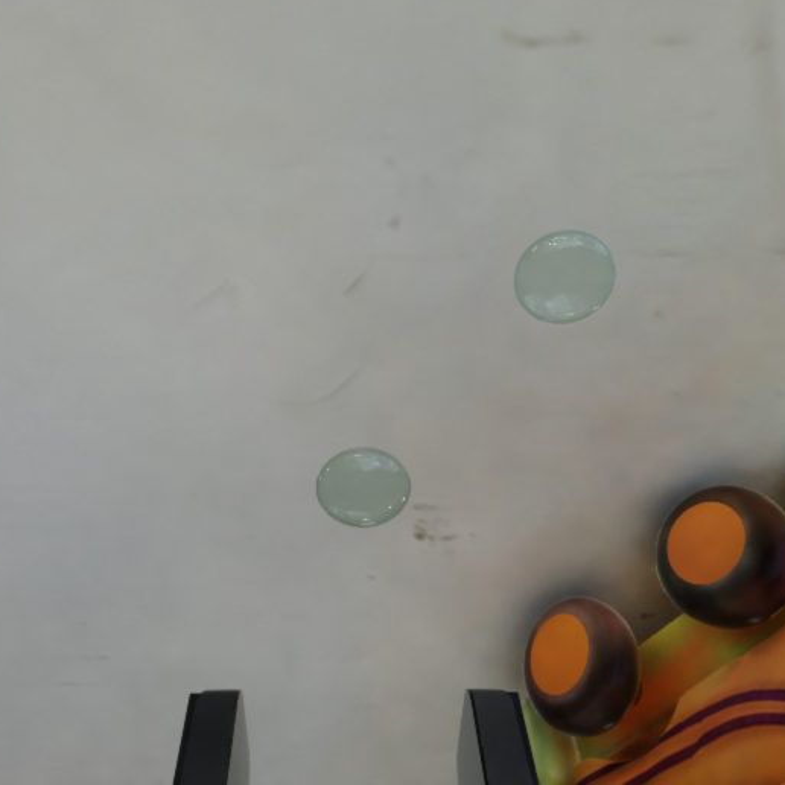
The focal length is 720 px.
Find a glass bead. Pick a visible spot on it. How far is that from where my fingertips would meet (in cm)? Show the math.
Where the fingertips would meet: at (355, 723), depth ≈ 11.2 cm
Glass bead: at (559, 274), depth ≈ 13.0 cm
Ahead = object depth − fingertip depth = 13.0 − 11.2 = 1.8 cm
Right of the fingertips ≈ 3.7 cm
Down from the fingertips ≈ -7.0 cm
Distance = √(ahead² + right² + down²) = √(1.8² + 3.7² + (-7.0)²) = 8.1 cm
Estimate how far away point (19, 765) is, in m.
0.210
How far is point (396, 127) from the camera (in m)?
0.126
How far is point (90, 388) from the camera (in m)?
0.151
